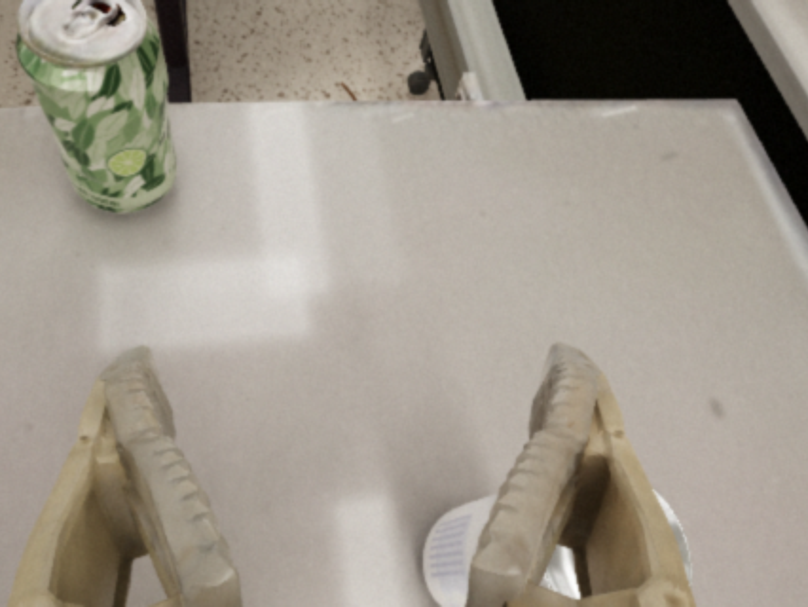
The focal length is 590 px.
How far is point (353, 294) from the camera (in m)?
0.36
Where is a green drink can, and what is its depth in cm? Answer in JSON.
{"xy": [95, 57], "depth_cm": 25.3}
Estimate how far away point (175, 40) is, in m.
1.39
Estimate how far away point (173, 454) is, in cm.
11.4
